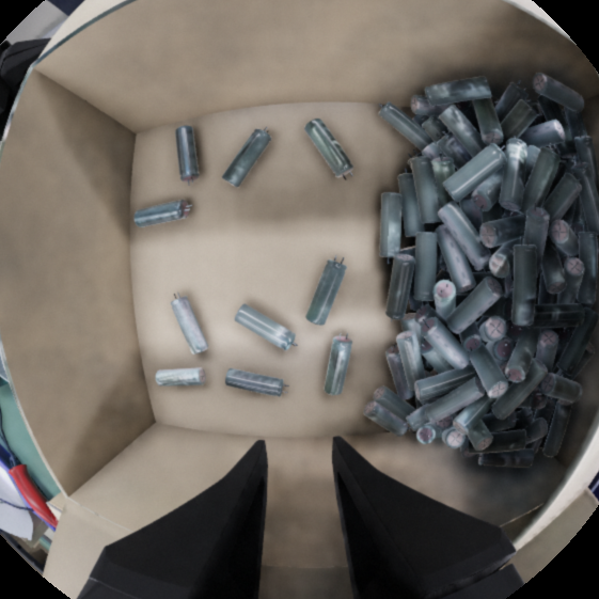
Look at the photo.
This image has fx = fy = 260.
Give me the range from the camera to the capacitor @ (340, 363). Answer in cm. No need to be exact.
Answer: 17 cm.
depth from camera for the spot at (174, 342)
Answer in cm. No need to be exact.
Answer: Maybe 18 cm.
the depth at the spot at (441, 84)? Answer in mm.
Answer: It's 99 mm away.
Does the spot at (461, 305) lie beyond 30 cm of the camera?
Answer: No.
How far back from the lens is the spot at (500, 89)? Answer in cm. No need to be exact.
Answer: The camera is 9 cm from the spot at (500, 89).
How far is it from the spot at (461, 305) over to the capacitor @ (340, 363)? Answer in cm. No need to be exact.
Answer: About 8 cm.
